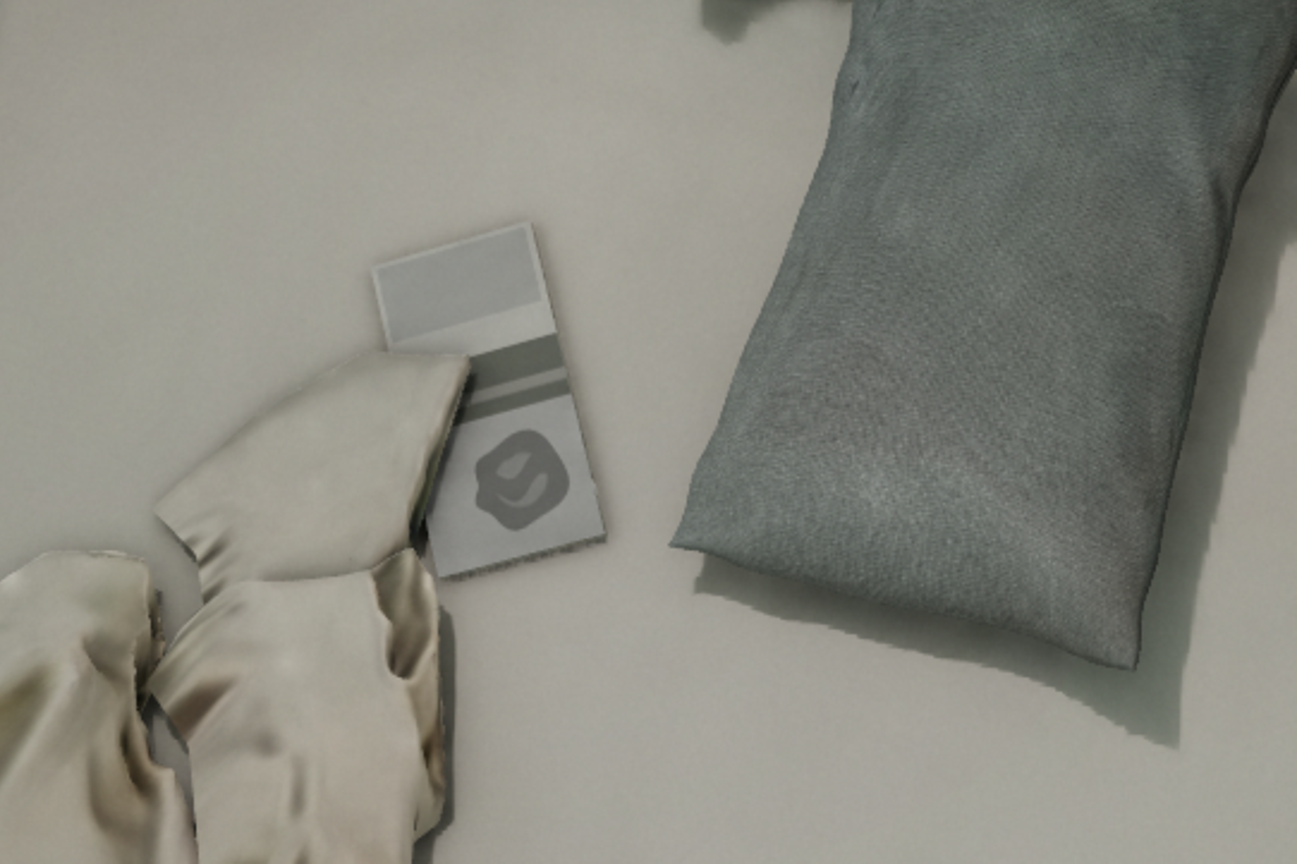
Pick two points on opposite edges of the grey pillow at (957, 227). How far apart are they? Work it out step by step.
Physical size ≈ 24.6 cm
Endpoints: (809, 187), (1215, 297)
Size in pixels = √((1215 − 809)² + (297 − 187)²) = 421 px
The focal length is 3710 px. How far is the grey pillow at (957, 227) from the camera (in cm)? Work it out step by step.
Depth = focal length × physical size ÷ size in pixels = 3710 × 24.6 ÷ 421 = 216.8 cm
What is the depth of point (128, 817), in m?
2.208
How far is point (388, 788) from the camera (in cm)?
212.5
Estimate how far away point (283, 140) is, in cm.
235.4
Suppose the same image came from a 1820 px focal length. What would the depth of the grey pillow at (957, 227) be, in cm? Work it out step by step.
Depth = focal length × physical size ÷ size in pixels = 1820 × 24.6 ÷ 421 = 106.3 cm
